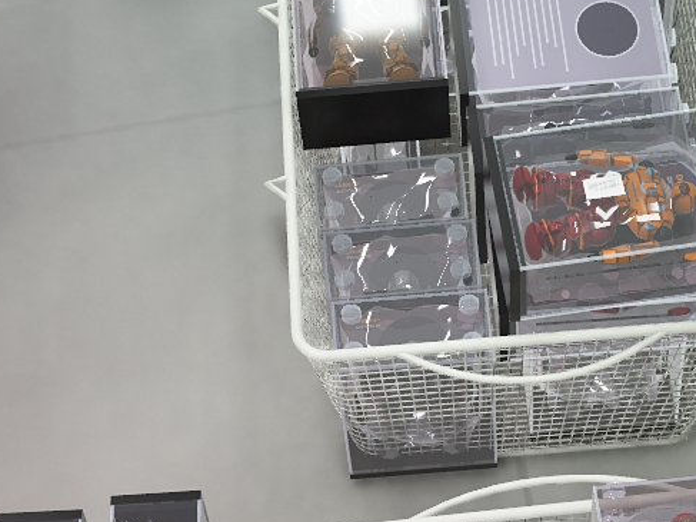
How much distance lies between the case seen at (363, 85) and the white wire basket seen at (289, 149), point to point? Write numbers in words.
Six centimetres

Pixel (669, 325) is how far from pixel (363, 405)? Write numbers in words.
Seventeen centimetres

Is the white wire basket seen at (289, 149) nearer than 60 centimetres to the camera or not?
No

